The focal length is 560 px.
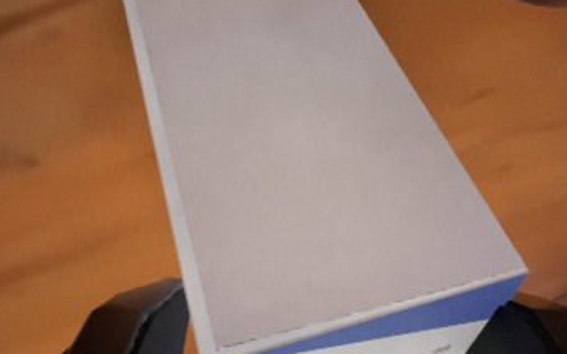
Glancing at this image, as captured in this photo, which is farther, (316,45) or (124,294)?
(316,45)

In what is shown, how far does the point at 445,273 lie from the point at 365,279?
1.2 cm

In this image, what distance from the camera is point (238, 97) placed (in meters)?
0.098

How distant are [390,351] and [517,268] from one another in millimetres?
23

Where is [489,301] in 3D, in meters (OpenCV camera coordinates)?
(0.031, 0.019, 0.081)

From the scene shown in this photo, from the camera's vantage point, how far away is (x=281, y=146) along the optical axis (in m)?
0.091

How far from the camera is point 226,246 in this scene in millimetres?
78

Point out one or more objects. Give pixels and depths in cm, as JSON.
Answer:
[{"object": "white box", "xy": [340, 257], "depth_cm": 7.7}]

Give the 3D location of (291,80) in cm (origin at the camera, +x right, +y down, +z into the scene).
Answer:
(0.2, -1.7, 10.1)

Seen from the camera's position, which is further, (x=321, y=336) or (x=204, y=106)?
(x=204, y=106)

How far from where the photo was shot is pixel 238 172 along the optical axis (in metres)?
0.087

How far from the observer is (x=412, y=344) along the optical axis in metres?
0.086

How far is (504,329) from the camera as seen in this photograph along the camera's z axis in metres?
0.082

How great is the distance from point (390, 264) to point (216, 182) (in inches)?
1.13

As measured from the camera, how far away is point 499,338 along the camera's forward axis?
0.083 m

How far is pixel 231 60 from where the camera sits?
10.4 cm

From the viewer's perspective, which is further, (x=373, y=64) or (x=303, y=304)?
(x=373, y=64)
